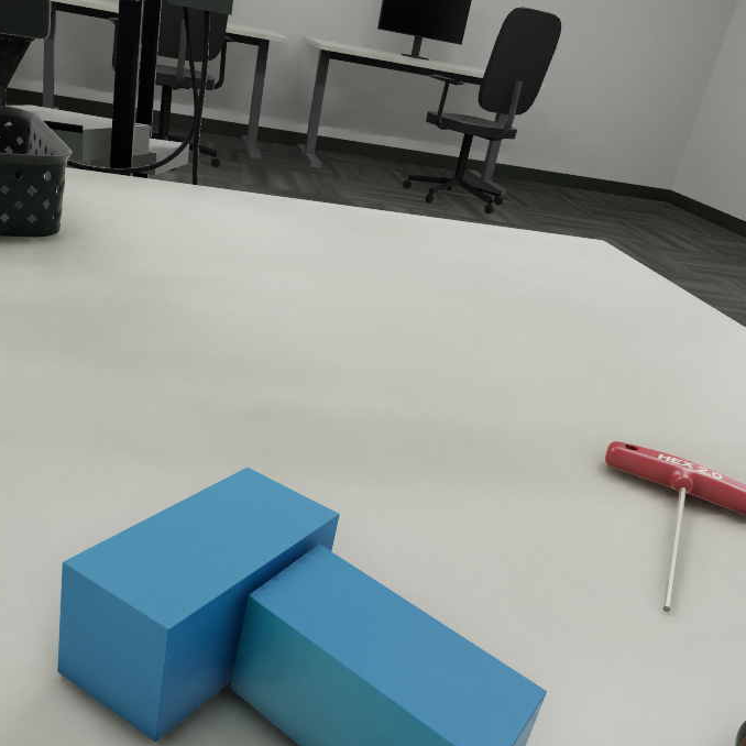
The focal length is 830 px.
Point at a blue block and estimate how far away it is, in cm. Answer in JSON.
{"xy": [192, 571], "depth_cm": 23.5}
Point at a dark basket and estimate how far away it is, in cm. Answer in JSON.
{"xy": [3, 188], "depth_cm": 70.8}
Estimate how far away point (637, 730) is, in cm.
26.7
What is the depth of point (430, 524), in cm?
35.6
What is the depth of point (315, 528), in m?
0.264
